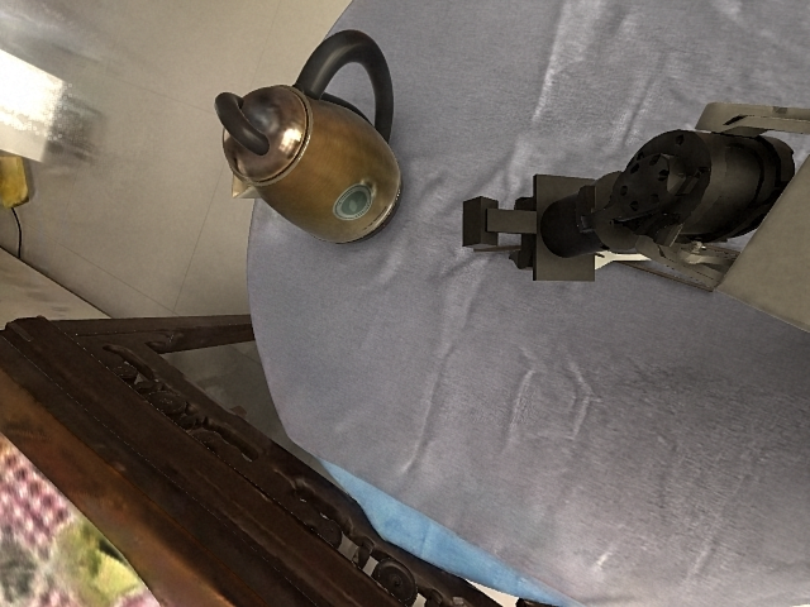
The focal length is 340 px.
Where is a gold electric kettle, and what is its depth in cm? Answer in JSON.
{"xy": [306, 130], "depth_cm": 31.9}
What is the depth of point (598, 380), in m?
0.42
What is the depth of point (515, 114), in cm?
44.7
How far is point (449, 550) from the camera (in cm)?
46.2
